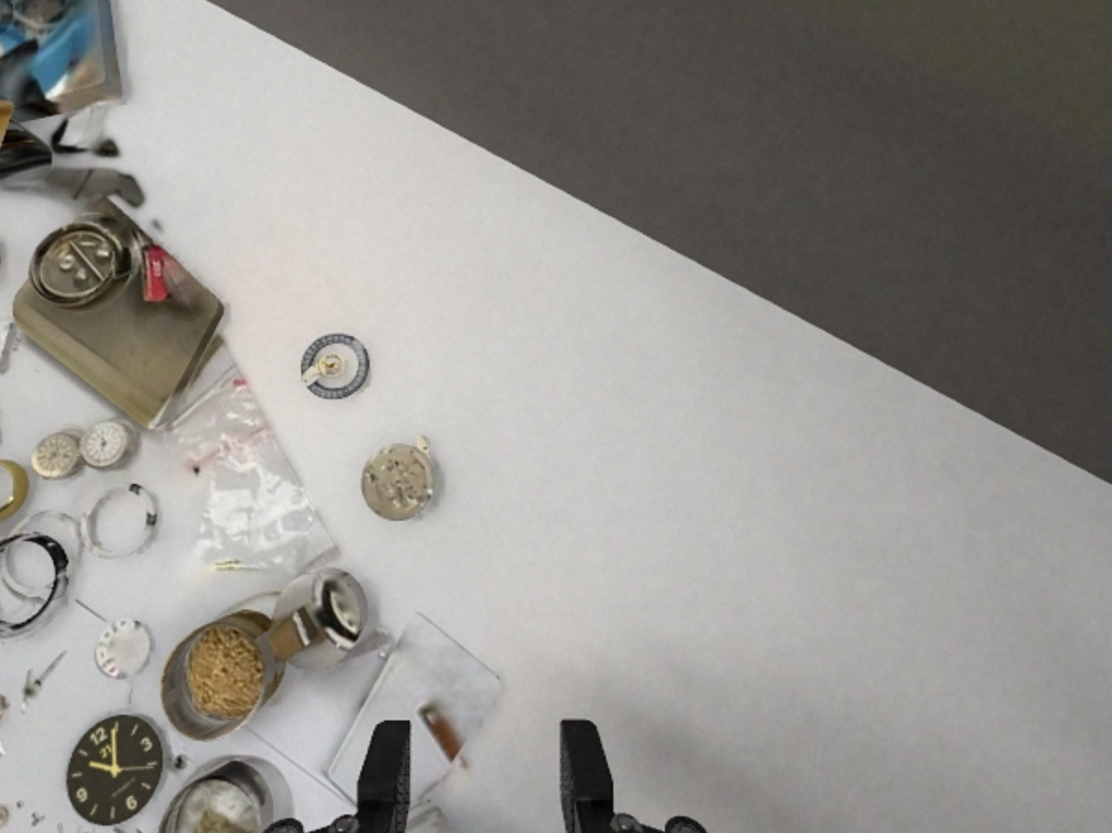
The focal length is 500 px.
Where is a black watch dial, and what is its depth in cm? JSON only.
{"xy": [104, 796], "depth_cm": 15.6}
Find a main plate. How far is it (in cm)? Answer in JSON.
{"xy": [409, 473], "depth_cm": 17.7}
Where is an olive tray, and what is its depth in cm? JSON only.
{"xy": [84, 318], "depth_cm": 19.2}
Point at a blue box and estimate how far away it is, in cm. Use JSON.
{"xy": [8, 21], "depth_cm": 22.0}
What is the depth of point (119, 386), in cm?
18.5
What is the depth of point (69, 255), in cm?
19.4
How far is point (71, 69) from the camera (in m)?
0.214
